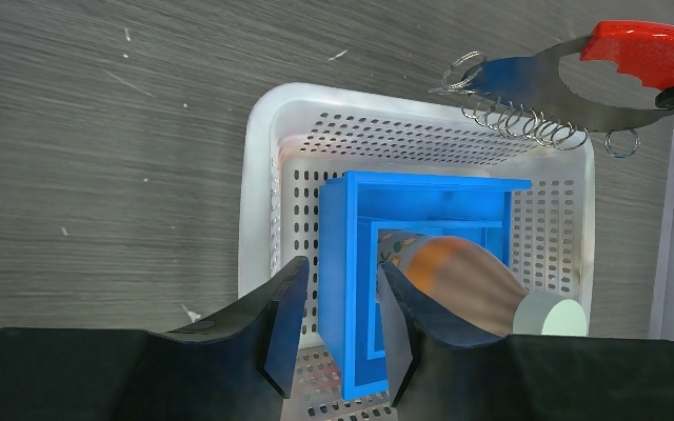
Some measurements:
Q1. Left/right offset of the white plastic basket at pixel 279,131 with respect to the end effector? I need it in cm.
A1. Left by 4.9 centimeters.

Q2. Left/right offset of the spot at pixel 154,278 with respect to the end effector? I need it in cm.
A2. Left by 16.3 centimeters.

Q3. Left/right offset of the spot at pixel 65,79 with respect to the end effector? I need it in cm.
A3. Left by 21.9 centimeters.

